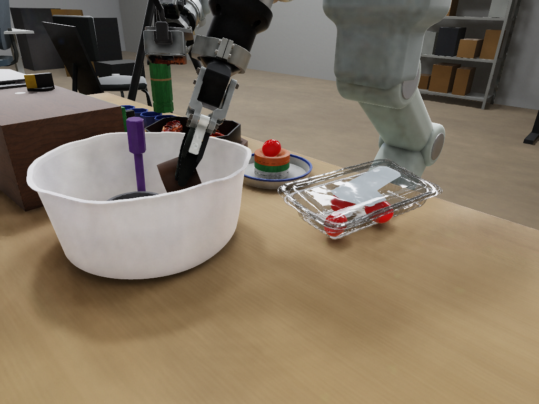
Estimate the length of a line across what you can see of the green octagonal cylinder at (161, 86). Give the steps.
Real span ≈ 4.1 cm
Endpoints: (151, 88), (172, 86)
Span in the image = √((172 - 151)² + (88 - 86)²) = 21 px
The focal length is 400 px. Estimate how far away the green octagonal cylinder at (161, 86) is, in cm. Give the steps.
Distance from the camera = focal length · real span / span in the image = 400 · 4.1 / 21 = 78.1 cm
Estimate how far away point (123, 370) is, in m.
0.29
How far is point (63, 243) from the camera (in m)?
0.39
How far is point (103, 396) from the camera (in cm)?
27.1
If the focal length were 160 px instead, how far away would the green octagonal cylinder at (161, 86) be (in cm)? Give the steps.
Distance from the camera = focal length · real span / span in the image = 160 · 4.1 / 21 = 31.2 cm
